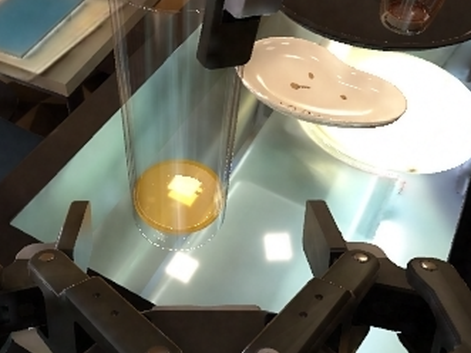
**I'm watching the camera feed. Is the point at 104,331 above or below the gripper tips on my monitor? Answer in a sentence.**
In the image, the point at 104,331 is below the gripper tips.

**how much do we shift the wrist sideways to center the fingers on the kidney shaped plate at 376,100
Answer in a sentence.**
To line the gripper up with the kidney shaped plate at 376,100, it needs to move 21.2 cm right.

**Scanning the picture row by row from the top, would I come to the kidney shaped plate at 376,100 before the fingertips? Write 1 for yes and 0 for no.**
1.

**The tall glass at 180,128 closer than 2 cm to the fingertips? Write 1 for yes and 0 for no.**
0

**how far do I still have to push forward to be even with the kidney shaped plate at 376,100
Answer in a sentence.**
Along the gripper's pointing direction, the kidney shaped plate at 376,100 lies ahead of the fingertips by 38.2 cm.

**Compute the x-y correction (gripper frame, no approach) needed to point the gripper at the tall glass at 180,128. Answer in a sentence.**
The sideways and vertical offset from the gripper's axis to the tall glass at 180,128 is 0.7 cm left and 2.4 cm up.

